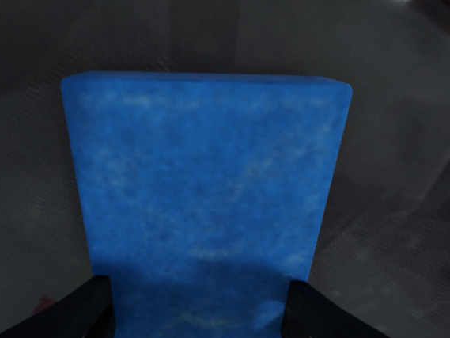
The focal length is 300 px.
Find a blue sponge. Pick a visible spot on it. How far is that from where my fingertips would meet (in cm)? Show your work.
Where the fingertips would meet: pixel (199, 277), depth ~ 11.7 cm
Blue sponge: pixel (181, 174), depth ~ 8.3 cm
Ahead = object depth - fingertip depth = 8.3 - 11.7 = -3.4 cm
Right of the fingertips ~ -0.5 cm
Down from the fingertips ~ -3.8 cm
Total distance = sqrt(ahead**2 + right**2 + down**2) = sqrt((-3.4)**2 + (-0.5)**2 + (-3.8)**2) = 5.1 cm
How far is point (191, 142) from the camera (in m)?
0.079
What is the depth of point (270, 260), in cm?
9.6
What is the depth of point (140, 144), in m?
0.079
